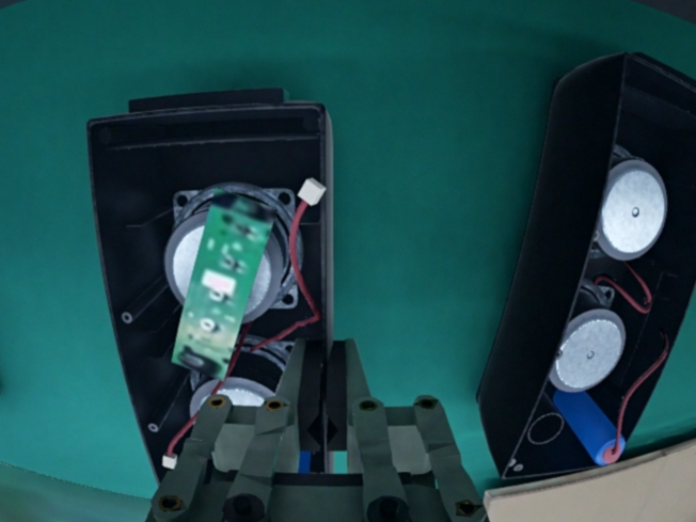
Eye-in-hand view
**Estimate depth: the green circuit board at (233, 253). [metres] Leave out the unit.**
0.166

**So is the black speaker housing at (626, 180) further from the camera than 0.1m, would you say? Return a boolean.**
True

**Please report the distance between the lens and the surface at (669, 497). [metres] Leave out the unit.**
0.303

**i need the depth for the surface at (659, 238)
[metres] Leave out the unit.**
0.210

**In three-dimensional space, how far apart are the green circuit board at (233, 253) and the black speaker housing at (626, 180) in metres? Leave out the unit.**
0.188

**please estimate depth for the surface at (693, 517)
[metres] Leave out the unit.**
0.324

